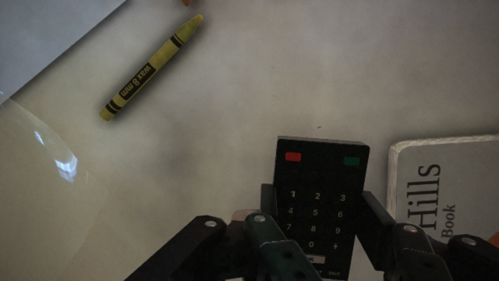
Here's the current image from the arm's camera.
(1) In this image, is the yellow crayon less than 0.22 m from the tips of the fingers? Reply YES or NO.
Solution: YES
